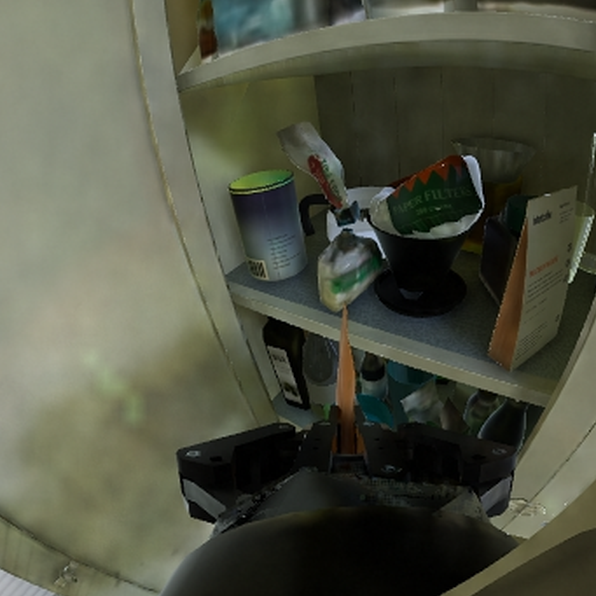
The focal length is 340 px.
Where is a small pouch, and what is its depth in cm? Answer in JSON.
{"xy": [357, 266], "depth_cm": 37.0}
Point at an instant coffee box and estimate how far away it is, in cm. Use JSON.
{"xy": [553, 242], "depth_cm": 23.8}
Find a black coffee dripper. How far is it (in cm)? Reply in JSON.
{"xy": [415, 271], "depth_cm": 36.0}
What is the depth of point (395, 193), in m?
0.295
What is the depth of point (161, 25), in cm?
22.4
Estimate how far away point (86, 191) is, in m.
0.207
